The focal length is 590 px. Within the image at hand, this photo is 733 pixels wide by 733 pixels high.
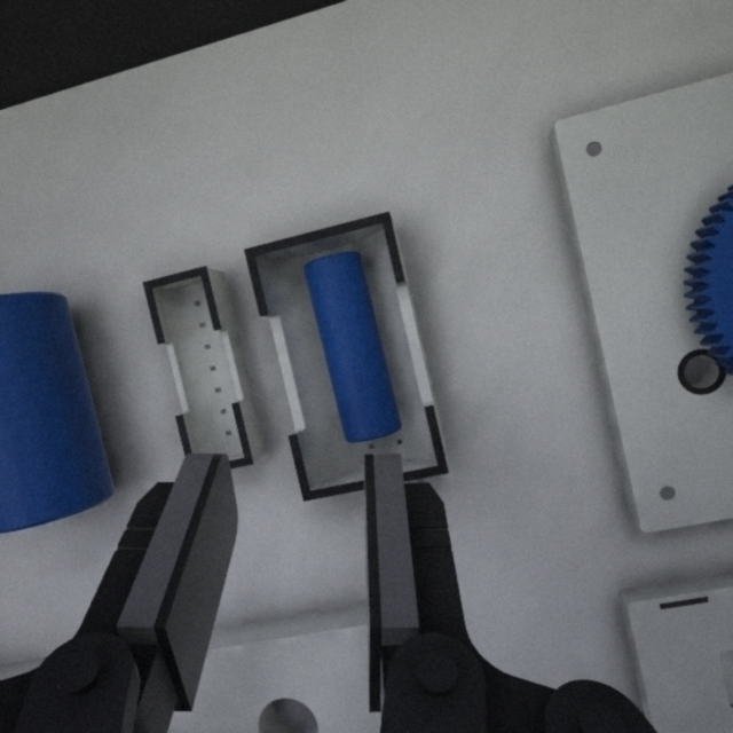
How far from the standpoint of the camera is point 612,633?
167 mm

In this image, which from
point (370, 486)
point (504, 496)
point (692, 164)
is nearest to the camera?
point (370, 486)

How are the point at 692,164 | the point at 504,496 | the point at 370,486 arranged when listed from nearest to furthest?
1. the point at 370,486
2. the point at 692,164
3. the point at 504,496

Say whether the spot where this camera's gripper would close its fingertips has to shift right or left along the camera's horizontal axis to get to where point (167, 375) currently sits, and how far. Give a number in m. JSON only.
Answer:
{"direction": "left", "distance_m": 0.046}

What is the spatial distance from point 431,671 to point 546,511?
0.341 ft

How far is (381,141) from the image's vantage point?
166mm

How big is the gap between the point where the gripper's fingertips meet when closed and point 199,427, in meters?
0.07

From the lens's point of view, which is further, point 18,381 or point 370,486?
point 18,381

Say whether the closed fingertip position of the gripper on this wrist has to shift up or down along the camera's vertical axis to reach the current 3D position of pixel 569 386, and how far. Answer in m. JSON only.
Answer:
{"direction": "up", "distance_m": 0.022}

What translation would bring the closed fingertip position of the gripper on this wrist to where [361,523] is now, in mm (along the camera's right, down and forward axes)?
(12, 19, 63)

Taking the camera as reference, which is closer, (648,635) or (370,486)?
(370,486)

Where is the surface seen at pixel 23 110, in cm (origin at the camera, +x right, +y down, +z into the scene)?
(-10.3, -7.7, 17.9)

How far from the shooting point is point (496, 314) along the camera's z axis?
0.541 ft

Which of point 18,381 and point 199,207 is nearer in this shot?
point 18,381

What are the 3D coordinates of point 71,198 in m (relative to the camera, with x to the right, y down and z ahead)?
(-0.089, -0.050, 0.179)

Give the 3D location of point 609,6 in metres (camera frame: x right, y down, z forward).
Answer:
(0.064, -0.094, 0.156)

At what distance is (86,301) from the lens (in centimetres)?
18.0

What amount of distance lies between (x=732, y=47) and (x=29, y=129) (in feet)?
0.65

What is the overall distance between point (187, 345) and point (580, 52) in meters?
0.13

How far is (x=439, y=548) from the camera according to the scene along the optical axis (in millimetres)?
96

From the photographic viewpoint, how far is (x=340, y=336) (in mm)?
152

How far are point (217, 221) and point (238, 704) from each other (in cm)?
13.8

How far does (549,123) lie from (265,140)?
0.08 m

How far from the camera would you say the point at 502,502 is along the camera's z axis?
16.8cm

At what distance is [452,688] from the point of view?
72 mm

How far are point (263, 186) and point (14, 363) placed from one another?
0.08 metres

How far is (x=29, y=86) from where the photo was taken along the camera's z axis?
0.605 ft
